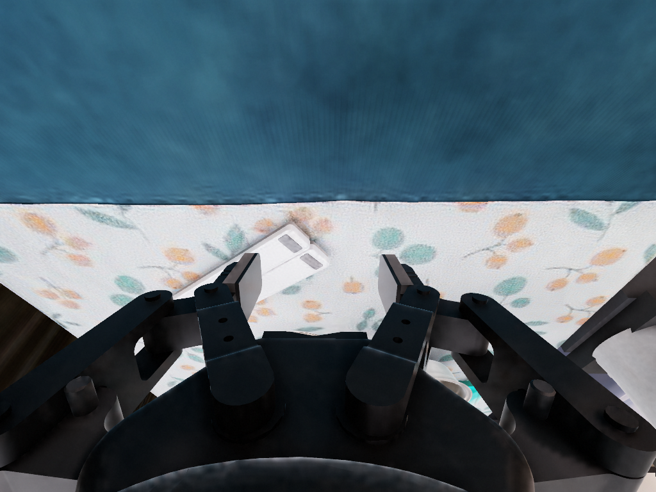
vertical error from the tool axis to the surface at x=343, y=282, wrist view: 8.6 cm down
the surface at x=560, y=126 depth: 20.8 cm
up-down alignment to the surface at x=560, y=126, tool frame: 7.4 cm up
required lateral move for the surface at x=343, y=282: right
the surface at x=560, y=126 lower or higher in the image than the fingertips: higher
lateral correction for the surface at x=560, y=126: right
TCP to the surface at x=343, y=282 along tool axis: 15.7 cm
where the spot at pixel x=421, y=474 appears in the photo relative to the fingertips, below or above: below
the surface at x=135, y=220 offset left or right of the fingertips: 17.1 cm to the left
